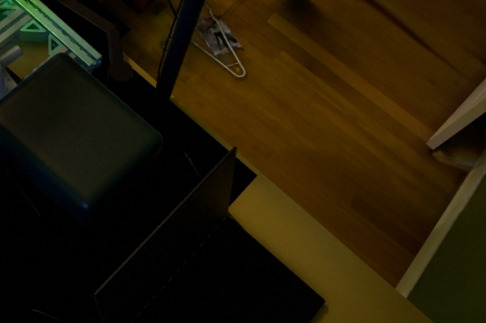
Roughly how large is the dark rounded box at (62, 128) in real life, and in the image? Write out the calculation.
Actual size ≈ 27.6 cm
Endpoints: (16, 86), (130, 189)
Size in the image = √((130 - 16)² + (189 - 86)²) = 154 px
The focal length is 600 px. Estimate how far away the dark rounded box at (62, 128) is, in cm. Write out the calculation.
Distance from the camera = focal length × actual size / size in the image = 600 × 27.6 / 154 = 107.5 cm
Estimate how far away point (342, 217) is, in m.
2.073
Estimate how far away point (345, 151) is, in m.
2.168
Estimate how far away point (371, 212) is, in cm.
210.0
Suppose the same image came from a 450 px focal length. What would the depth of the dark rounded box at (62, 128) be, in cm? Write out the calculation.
Distance from the camera = focal length × actual size / size in the image = 450 × 27.6 / 154 = 80.6 cm
